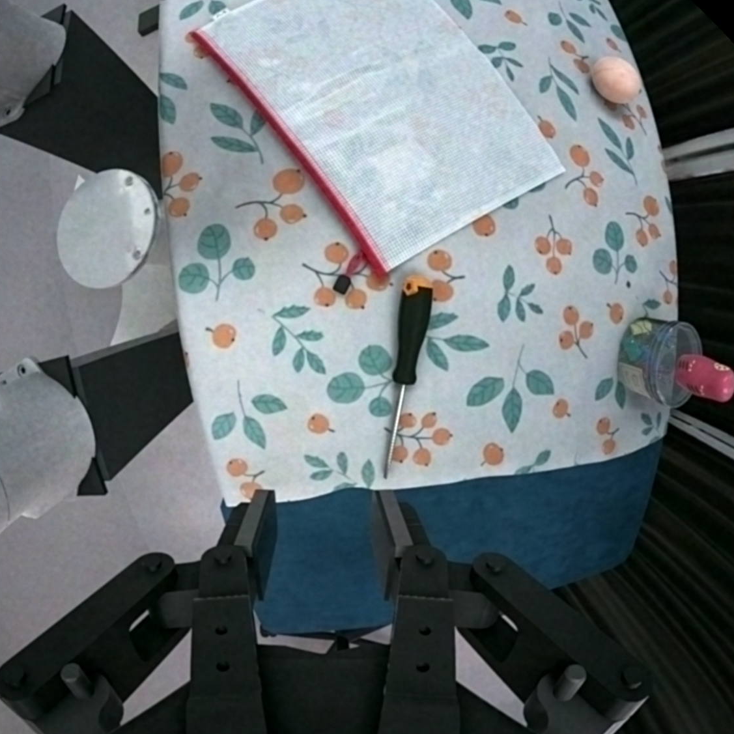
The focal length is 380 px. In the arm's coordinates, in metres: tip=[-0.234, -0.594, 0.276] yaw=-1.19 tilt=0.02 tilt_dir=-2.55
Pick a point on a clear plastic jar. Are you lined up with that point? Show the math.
Clear plastic jar: pixel (632, 375)
Going straight down, the gripper lands at: (323, 375)
Offset right in the picture ≈ 0.349 m
Offset up in the picture ≈ 0.012 m
Picture right, in the arm's axes = (cos(yaw), sin(yaw)) = (cos(-1.19), sin(-1.19)) = (0.372, -0.928)
Picture up, in the arm's axes = (-sin(yaw), cos(yaw)) = (0.928, 0.372)
Move = offset right × picture right + offset up × picture up = 0.349 × (0.372, -0.928) + 0.012 × (0.928, 0.372) = (0.141, -0.319) m
New position = tip + move = (-0.234, -0.594) + (0.141, -0.319) = (-0.093, -0.913) m
Length of the move = √(0.141² + (-0.319)²) = 0.349 m
Lined up (within 0.02 m)? 0.349 ≥ 0.02, so no
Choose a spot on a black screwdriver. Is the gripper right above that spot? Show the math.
Black screwdriver: pixel (417, 312)
Going straight down, the gripper lands at: (323, 375)
Offset right in the picture ≈ 0.081 m
Offset up in the picture ≈ 0.062 m
Picture right, in the arm's axes = (cos(yaw), sin(yaw)) = (cos(-1.19), sin(-1.19)) = (0.372, -0.928)
Picture up, in the arm's axes = (-sin(yaw), cos(yaw)) = (0.928, 0.372)
Move = offset right × picture right + offset up × picture up = 0.081 × (0.372, -0.928) + 0.062 × (0.928, 0.372) = (0.088, -0.052) m
New position = tip + move = (-0.234, -0.594) + (0.088, -0.052) = (-0.146, -0.646) m
Length of the move = √(0.088² + (-0.052)²) = 0.102 m
Lined up (within 0.02 m)? 0.102 ≥ 0.02, so no
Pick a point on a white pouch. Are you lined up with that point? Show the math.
White pouch: pixel (417, 125)
Going straight down, the gripper lands at: (323, 375)
Offset right in the picture ≈ 0.090 m
Offset up in the picture ≈ 0.247 m
Picture right, in the arm's axes = (cos(yaw), sin(yaw)) = (cos(-1.19), sin(-1.19)) = (0.372, -0.928)
Picture up, in the arm's axes = (-sin(yaw), cos(yaw)) = (0.928, 0.372)
Move = offset right × picture right + offset up × picture up = 0.090 × (0.372, -0.928) + 0.247 × (0.928, 0.372) = (0.263, 0.008) m
New position = tip + move = (-0.234, -0.594) + (0.263, 0.008) = (0.029, -0.586) m
Length of the move = √(0.263² + 0.008²) = 0.263 m
Lined up (within 0.02 m)? 0.263 ≥ 0.02, so no
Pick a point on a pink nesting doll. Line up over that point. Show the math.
Pink nesting doll: pixel (721, 378)
Going straight down, the gripper lands at: (323, 375)
Offset right in the picture ≈ 0.380 m
Offset up in the picture ≈ 0.037 m
Picture right, in the arm's axes = (cos(yaw), sin(yaw)) = (cos(-1.19), sin(-1.19)) = (0.372, -0.928)
Picture up, in the arm's axes = (-sin(yaw), cos(yaw)) = (0.928, 0.372)
Move = offset right × picture right + offset up × picture up = 0.380 × (0.372, -0.928) + 0.037 × (0.928, 0.372) = (0.176, -0.339) m
New position = tip + move = (-0.234, -0.594) + (0.176, -0.339) = (-0.058, -0.933) m
Length of the move = √(0.176² + (-0.339)²) = 0.382 m
Lined up before moving (within 0.02 m)? 0.382 ≥ 0.02, so no
